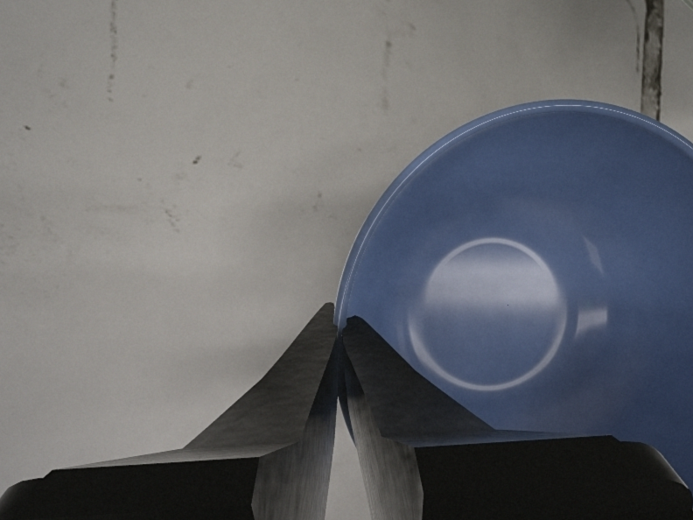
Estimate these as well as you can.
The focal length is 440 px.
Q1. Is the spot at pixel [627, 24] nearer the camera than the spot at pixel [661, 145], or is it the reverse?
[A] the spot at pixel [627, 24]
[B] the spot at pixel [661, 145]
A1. B

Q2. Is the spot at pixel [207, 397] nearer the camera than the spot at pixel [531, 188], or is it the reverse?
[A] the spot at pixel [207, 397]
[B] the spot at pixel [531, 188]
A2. B

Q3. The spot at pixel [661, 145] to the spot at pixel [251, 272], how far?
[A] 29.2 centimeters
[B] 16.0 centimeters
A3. B

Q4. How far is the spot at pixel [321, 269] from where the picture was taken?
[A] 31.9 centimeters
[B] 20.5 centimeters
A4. B

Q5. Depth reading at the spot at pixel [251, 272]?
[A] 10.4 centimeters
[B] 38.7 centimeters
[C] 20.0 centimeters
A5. C

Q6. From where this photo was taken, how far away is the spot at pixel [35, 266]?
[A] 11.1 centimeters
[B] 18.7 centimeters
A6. B

